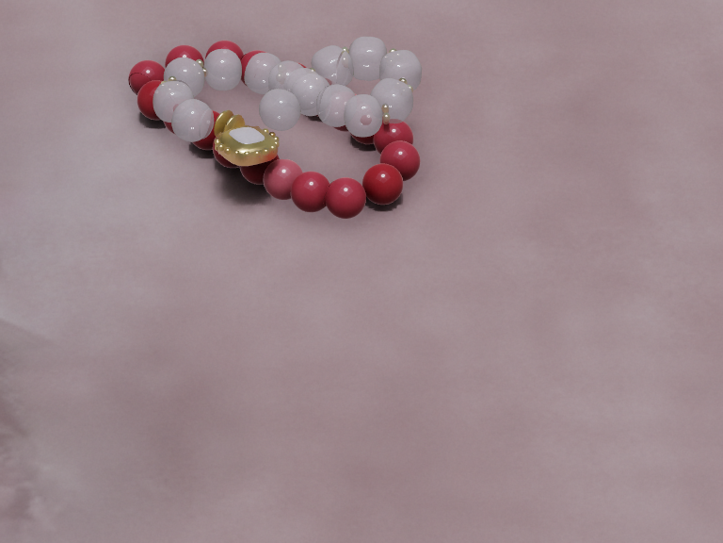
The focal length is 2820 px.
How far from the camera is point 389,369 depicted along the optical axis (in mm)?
661

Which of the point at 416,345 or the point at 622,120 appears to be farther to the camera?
the point at 622,120

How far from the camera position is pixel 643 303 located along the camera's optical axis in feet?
2.217

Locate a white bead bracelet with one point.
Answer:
(331,63)

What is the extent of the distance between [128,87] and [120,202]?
0.045 metres

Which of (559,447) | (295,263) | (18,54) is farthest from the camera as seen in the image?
(18,54)

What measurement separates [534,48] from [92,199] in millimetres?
126

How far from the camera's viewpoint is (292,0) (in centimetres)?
76.5

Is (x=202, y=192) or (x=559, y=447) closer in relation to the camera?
(x=559, y=447)

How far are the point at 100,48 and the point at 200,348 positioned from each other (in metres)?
0.118

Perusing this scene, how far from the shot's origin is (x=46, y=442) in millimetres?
643

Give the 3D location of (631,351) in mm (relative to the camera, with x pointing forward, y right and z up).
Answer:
(664, 63, -19)

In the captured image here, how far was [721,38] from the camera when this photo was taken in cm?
74.9

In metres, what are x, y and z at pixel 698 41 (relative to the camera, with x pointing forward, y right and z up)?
(0.748, 0.089, 0.061)

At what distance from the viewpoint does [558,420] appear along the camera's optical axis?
0.648m

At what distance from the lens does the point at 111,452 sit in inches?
25.20

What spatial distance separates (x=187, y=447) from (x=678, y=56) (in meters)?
0.187

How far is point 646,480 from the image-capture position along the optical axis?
63.4 cm
